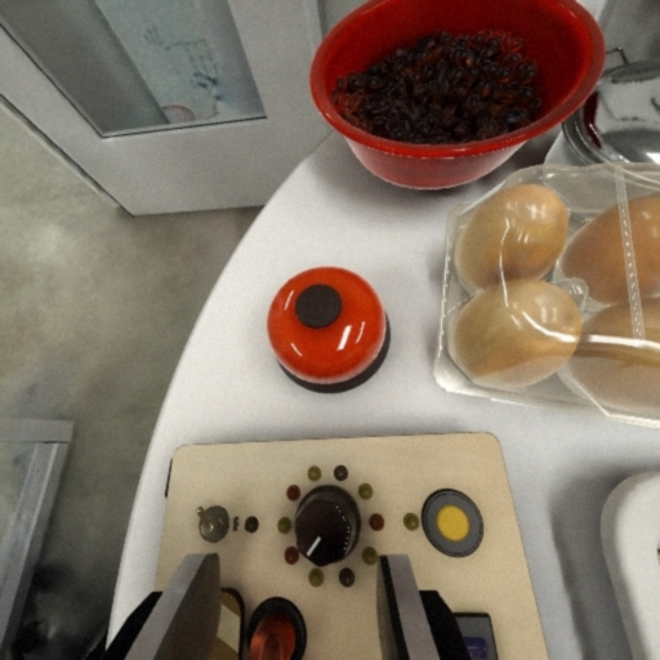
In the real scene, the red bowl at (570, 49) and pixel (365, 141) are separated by 5.4 inches, point to point.
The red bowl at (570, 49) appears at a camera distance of 6.7 inches.
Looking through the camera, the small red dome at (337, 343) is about 5.5 inches away.
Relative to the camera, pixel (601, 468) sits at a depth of 5.5 inches.
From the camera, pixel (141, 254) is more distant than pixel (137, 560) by 41.5 inches.
